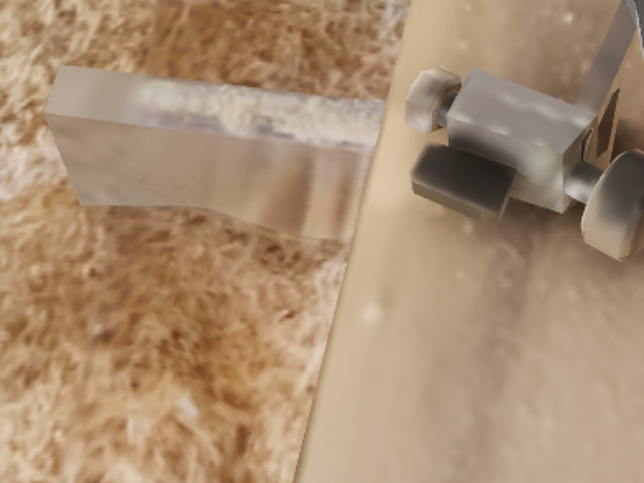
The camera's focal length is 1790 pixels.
From where this photo was taken, how far away is the surface at [450, 147]?
A) 24.2 inches
B) 8.5 inches
C) 5.1 inches
D) 14.4 inches
D
I want to know how far the surface at [482, 84] is from the surface at [406, 109].
0.8 inches
How far away from the viewer does the surface at [482, 84] sit?
A) 9.2 inches
B) 5.9 inches
C) 14.3 inches
D) 3.8 inches
C
What distance is the surface at [482, 176] from the camera at?
A) 14.2 inches
B) 7.1 inches
C) 56.8 inches
D) 28.4 inches
A
Give the depth of the surface at [501, 102] relative to the camera.
A) 14.1 inches
B) 7.0 inches
A
